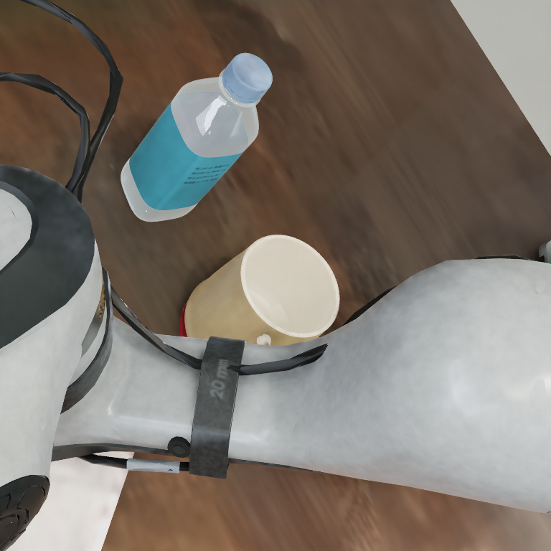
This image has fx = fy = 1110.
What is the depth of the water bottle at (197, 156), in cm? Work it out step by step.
True size ≈ 6.2 cm
Edges: (156, 120), (220, 177)
Apparent size = √((220 − 156)² + (177 − 120)²) = 86 px
Depth = focal length × true size / apparent size = 1110 × 6.2 / 86 = 80.0 cm
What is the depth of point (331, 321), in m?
0.778
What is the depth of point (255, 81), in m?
0.732
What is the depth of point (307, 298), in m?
0.829
